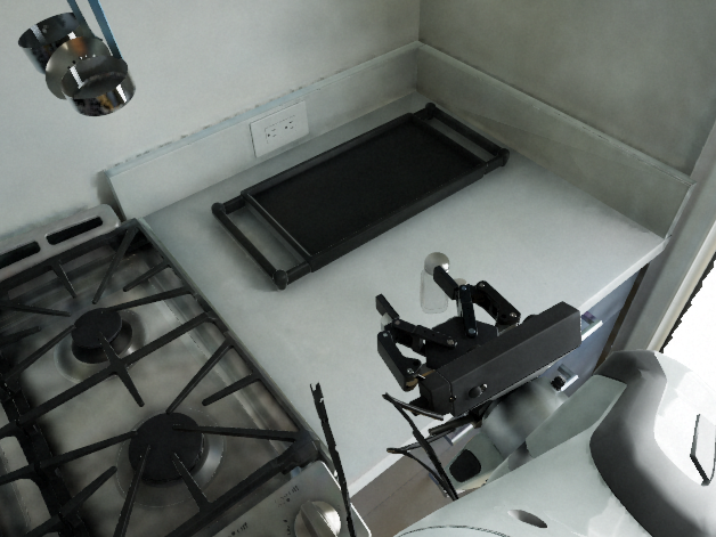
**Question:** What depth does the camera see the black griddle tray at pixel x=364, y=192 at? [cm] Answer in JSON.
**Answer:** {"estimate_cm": 106.0}

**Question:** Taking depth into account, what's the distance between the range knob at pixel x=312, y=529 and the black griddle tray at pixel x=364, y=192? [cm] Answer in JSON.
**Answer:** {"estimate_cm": 58.2}

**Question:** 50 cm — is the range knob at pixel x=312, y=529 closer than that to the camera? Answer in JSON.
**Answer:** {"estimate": false}

